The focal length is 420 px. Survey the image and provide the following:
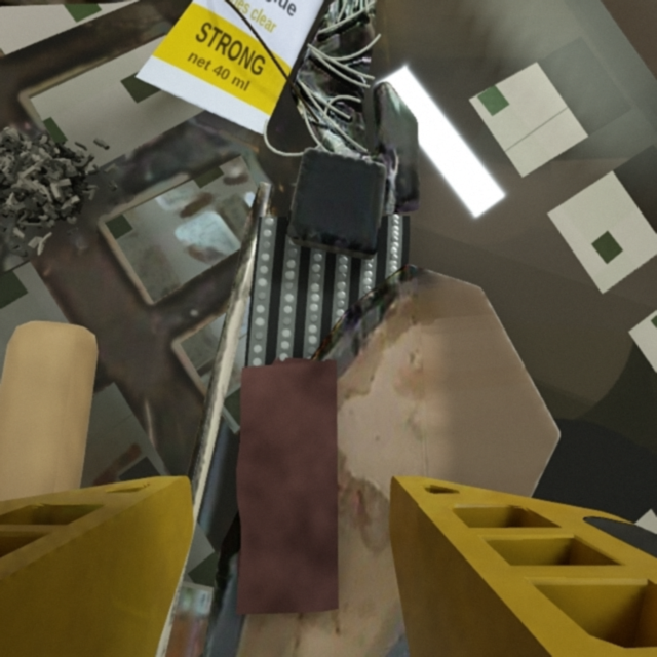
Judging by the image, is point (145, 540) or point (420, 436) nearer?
point (145, 540)

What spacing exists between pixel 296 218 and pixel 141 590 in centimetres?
10.0

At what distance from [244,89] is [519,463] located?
0.160 metres

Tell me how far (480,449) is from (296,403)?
0.207 ft

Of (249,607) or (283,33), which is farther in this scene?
(283,33)

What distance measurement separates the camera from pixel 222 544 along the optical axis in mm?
129

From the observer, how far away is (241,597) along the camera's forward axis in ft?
0.400

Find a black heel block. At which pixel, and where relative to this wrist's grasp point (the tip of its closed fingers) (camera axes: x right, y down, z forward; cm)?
(333,196), offset (1.0, -7.6, 4.8)

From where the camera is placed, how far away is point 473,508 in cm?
6.2

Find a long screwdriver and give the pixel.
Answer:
[237,302]

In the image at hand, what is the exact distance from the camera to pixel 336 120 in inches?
6.09

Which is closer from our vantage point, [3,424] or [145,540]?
[145,540]

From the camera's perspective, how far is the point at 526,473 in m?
0.140

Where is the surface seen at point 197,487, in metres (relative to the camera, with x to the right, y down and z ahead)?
(-0.040, 0.049, 0.129)

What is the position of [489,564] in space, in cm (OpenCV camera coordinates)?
(1.6, 2.3, 4.1)

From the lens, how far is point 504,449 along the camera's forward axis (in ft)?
0.459

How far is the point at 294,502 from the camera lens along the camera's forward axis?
0.126m

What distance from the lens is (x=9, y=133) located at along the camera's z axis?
0.443 ft

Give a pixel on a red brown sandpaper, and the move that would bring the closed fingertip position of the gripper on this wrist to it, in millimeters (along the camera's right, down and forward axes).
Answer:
[269, 578], offset (-9, 38, 38)

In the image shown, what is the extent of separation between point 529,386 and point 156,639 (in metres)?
0.127
